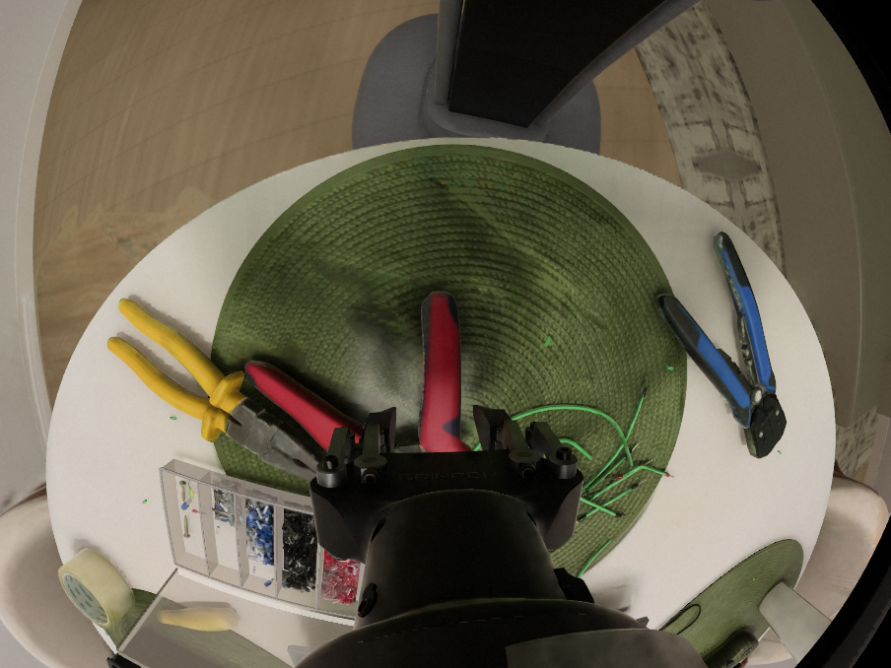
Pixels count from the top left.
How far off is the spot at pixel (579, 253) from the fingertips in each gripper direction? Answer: 10.1 centimetres to the right, then 10.1 centimetres up, then 2.2 centimetres forward
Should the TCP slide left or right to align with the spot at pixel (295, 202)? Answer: left
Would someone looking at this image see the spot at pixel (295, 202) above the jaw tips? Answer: yes
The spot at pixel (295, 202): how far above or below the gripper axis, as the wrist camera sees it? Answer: 13.4 centimetres up
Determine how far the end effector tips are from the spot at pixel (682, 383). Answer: 20.6 centimetres
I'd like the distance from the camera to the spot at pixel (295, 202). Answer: 23.7 centimetres
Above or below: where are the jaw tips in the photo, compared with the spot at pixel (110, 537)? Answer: above
